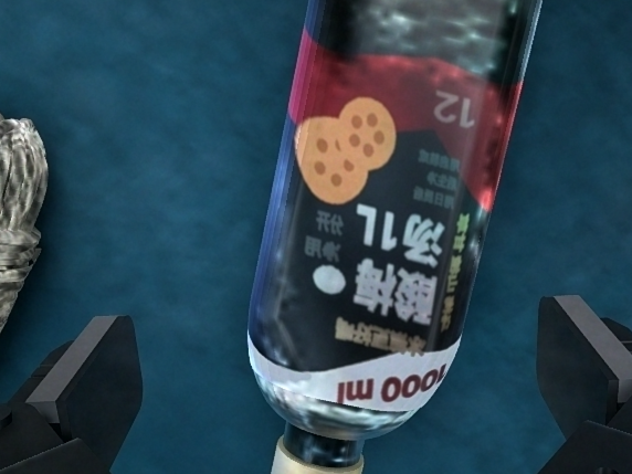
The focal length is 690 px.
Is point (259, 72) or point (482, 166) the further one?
point (259, 72)

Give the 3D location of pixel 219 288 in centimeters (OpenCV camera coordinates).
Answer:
(-3.7, 2.0, 26.2)

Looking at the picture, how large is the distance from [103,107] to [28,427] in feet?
0.57

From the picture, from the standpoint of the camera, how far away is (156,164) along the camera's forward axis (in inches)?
10.08

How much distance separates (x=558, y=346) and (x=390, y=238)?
0.07 m

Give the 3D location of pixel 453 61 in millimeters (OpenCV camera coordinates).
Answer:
(37, -47, 186)

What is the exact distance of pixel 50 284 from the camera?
0.26 metres

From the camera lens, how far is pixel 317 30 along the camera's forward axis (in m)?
0.19

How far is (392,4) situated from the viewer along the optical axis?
184 mm

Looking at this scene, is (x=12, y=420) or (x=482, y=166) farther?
(x=482, y=166)

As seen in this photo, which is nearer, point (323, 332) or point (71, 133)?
point (323, 332)

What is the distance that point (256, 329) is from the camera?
0.20 metres

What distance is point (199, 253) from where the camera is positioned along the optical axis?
10.24 inches

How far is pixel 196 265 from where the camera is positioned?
10.27 inches

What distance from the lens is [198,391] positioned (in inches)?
10.52

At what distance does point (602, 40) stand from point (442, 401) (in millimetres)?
146

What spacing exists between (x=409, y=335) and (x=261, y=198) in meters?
0.09
